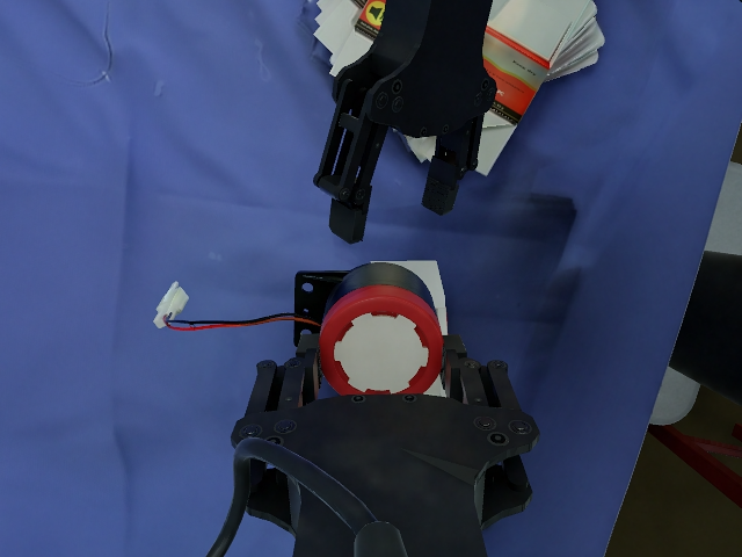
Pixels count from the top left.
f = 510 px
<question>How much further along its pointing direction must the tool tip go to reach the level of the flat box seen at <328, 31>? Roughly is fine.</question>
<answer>roughly 20 cm</answer>
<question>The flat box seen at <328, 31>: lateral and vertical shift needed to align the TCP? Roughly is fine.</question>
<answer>3 cm left / 14 cm up</answer>
